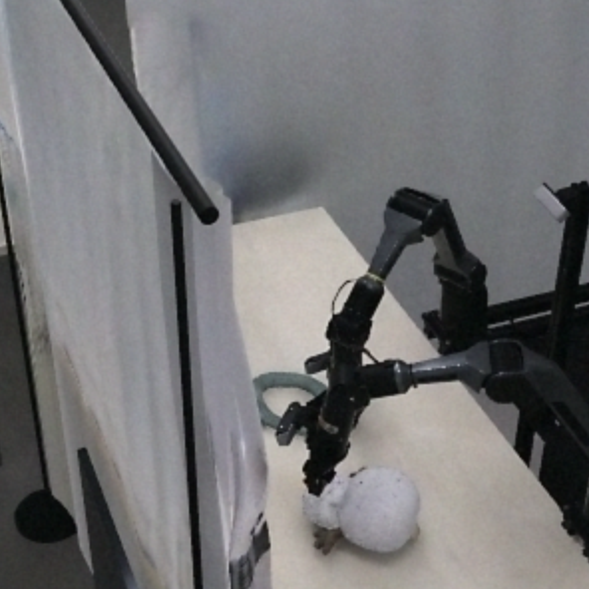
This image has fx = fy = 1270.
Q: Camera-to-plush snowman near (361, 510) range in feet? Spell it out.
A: seven feet
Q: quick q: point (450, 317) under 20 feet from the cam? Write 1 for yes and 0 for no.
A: 1
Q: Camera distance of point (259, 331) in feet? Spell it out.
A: nine feet
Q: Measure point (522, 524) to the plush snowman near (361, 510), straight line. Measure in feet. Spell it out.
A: one foot
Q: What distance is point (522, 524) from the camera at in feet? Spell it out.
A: seven feet
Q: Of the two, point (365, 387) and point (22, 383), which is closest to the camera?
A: point (365, 387)
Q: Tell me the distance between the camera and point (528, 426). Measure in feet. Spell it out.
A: nine feet
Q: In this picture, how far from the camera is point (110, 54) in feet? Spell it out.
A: five feet
